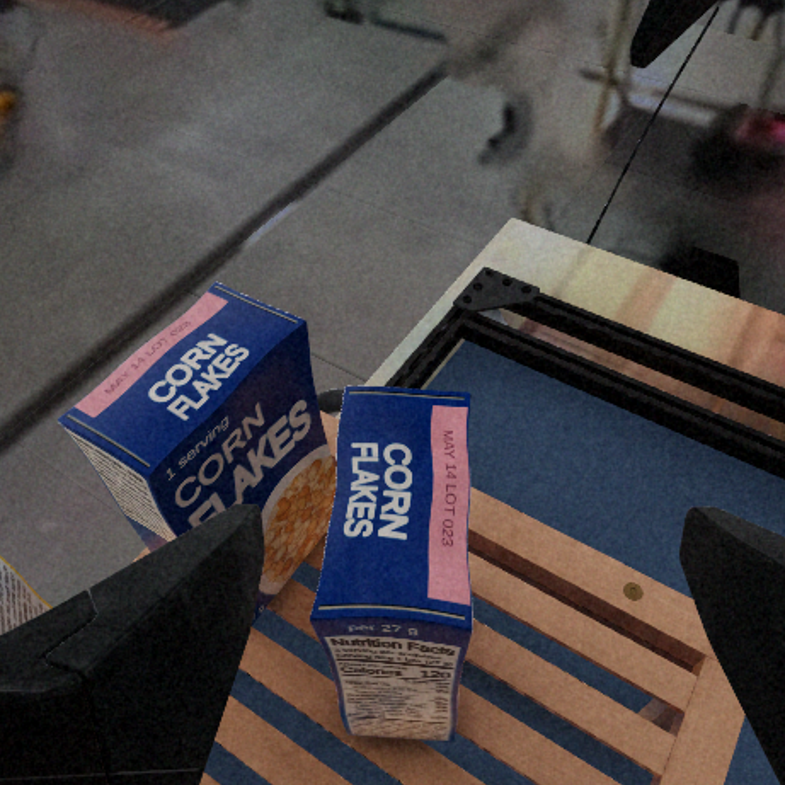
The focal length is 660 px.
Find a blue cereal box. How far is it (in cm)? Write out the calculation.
Position in the image: (404, 579)
Opposite edges: (323, 557), (467, 567)
Size in pixels = √((467 − 323)² + (567 − 557)²) = 144 px
Physical size ≈ 3.6 cm
Depth = focal length × physical size ÷ size in pixels = 660 × 3.6 ÷ 144 = 16.5 cm
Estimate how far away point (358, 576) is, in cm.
16.4
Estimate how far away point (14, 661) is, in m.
0.062
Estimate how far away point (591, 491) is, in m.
0.515
